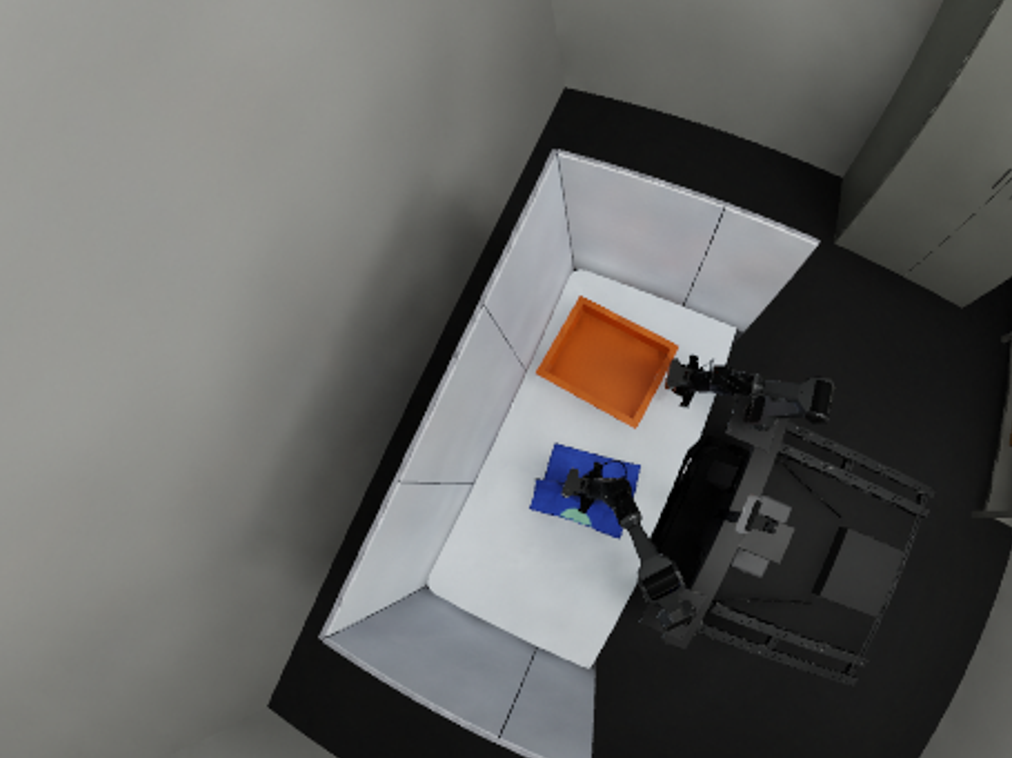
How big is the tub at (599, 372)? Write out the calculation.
True size: about 35.1 cm
Edges: (558, 332), (657, 388)
Size in the image = sqrt((657 - 558)^2 + (388 - 332)^2) = 114 px
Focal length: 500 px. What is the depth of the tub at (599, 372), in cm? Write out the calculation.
Depth = focal length * true size / size in the image = 500 * 35.1 / 114 = 153.9 cm
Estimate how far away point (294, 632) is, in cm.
219.5
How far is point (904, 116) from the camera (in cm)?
134.6
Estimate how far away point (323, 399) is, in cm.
176.4
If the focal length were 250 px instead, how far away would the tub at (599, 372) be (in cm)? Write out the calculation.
Depth = focal length * true size / size in the image = 250 * 35.1 / 114 = 77.0 cm
